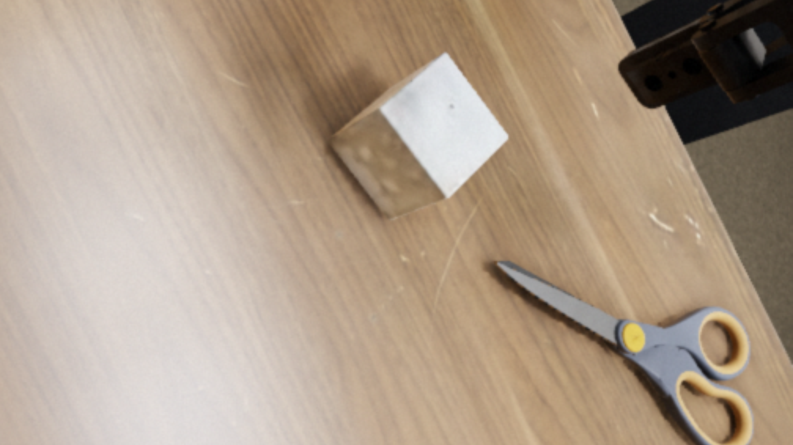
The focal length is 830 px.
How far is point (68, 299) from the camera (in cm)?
35.9
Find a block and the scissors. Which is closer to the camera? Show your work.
Block: at (442, 142), depth ~ 39.8 cm
Scissors: at (664, 343), depth ~ 48.5 cm
Compare the depths: 39.8 < 48.5
Closer: block
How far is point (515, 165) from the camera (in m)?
0.484
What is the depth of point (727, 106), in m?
0.763
